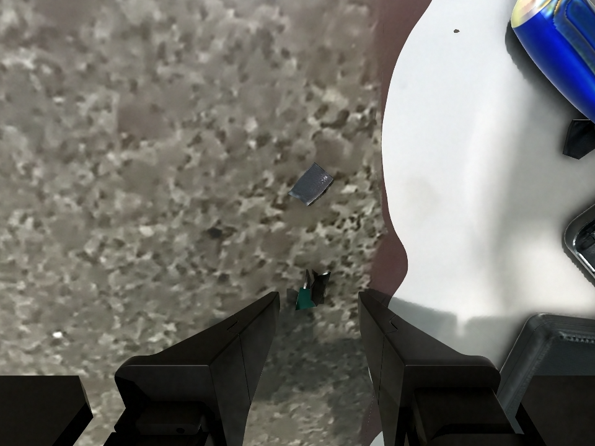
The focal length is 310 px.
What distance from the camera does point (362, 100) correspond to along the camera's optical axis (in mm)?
135

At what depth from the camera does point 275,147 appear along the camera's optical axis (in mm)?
149

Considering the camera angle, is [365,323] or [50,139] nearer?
[365,323]

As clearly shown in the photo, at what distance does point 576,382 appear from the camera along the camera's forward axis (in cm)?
7.4

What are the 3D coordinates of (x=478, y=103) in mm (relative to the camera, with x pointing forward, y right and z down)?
(129, 81, -53)

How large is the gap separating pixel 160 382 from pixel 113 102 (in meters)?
0.121

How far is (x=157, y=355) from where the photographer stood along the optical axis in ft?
0.325

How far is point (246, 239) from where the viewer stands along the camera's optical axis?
0.172m

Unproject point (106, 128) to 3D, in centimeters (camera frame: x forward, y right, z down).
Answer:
(15.5, -8.7, -4.4)

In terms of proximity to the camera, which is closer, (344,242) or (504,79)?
(504,79)

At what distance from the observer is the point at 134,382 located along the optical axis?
98 mm

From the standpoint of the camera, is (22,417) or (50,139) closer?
(22,417)

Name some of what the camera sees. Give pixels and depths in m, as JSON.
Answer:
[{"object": "small black scrap", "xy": [574, 144], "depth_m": 0.128}, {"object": "blue screwdriver", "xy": [581, 76], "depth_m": 0.103}]

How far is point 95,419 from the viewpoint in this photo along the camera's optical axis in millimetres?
254

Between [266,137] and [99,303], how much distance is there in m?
0.147

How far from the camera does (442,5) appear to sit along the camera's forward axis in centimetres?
11.7

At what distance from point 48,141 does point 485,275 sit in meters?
0.234

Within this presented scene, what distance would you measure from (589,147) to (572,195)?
0.082ft
